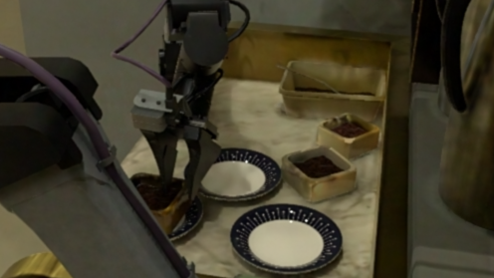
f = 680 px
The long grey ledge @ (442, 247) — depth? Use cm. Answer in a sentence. I'd estimate 65.3cm.
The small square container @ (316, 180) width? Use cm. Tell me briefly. 10.6cm, roughly.
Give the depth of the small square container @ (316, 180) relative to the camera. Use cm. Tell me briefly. About 100.3cm from the camera.
